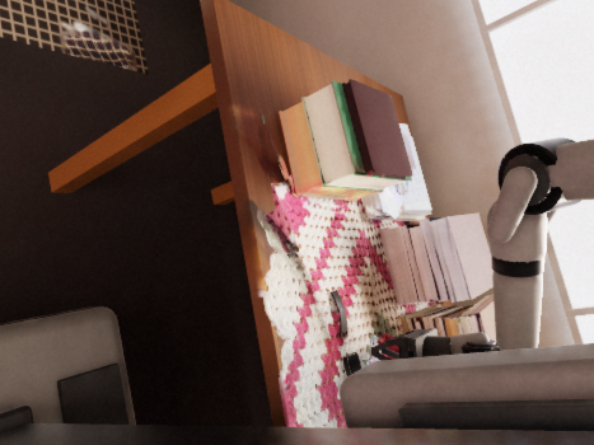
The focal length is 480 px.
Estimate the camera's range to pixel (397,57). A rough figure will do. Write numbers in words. one hundred fifty-five centimetres
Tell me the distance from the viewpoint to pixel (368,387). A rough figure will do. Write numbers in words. forty-nine centimetres
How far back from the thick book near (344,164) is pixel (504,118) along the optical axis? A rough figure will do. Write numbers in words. fifty-eight centimetres
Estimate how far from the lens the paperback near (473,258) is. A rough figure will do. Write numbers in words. one hundred six centimetres
